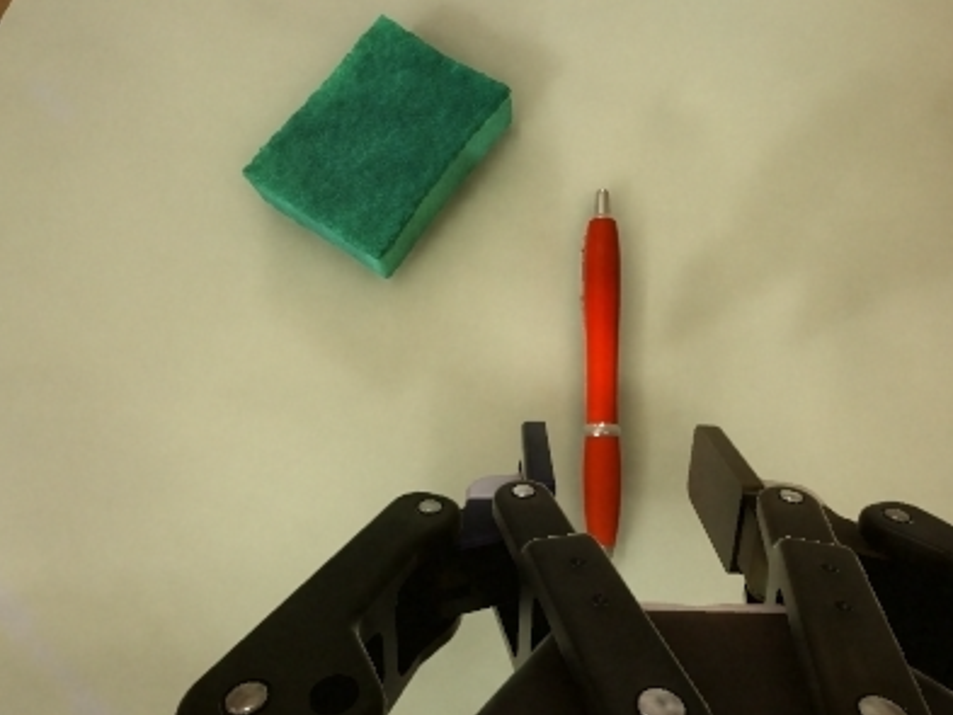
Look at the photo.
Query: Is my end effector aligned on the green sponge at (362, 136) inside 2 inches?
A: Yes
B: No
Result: B: No
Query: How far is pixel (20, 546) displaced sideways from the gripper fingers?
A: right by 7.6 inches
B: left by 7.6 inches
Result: B: left by 7.6 inches
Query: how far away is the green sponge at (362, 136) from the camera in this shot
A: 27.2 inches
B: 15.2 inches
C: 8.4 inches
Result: C: 8.4 inches
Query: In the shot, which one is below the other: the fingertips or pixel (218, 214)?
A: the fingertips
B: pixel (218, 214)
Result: A: the fingertips
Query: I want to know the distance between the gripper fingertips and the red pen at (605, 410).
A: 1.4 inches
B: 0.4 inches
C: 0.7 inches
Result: A: 1.4 inches
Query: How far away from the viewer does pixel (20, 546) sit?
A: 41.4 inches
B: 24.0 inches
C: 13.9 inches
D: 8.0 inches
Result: D: 8.0 inches
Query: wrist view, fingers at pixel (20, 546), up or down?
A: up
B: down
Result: B: down
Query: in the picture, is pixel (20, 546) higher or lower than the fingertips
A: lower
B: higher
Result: A: lower
